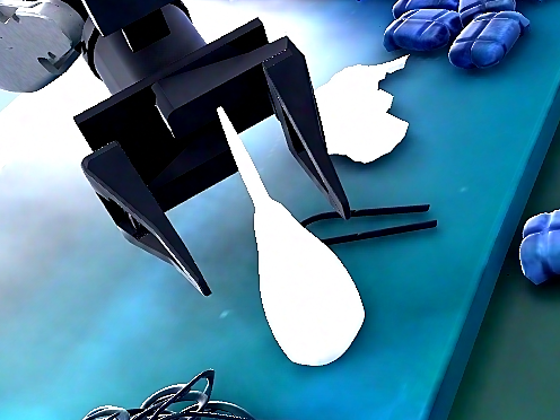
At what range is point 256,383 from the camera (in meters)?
0.408

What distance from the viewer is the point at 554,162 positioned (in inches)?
18.72

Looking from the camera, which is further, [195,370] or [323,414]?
[195,370]

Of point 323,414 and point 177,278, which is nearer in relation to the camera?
point 323,414

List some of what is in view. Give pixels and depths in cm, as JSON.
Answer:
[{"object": "white teardrop-shaped utensil", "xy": [308, 330], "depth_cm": 38.7}, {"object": "crumpled white rag", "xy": [346, 129], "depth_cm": 52.8}, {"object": "dark blue rounded block", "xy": [472, 49], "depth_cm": 54.6}]

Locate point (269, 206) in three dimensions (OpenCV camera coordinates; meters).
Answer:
(-0.004, -0.002, 0.376)

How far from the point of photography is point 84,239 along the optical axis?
579mm

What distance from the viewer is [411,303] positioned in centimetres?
41.0

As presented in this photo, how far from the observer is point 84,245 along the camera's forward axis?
573mm

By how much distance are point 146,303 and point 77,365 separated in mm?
47

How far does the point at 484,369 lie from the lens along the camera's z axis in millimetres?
382

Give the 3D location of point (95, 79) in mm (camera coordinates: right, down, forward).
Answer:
(-158, -111, 810)

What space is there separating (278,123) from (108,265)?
0.143m

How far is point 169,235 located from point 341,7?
354 millimetres

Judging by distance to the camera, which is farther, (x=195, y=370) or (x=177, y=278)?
(x=177, y=278)

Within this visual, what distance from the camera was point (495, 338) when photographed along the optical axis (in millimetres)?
394

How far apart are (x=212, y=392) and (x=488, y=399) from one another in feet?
0.391

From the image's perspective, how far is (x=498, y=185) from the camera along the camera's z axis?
1.486 ft
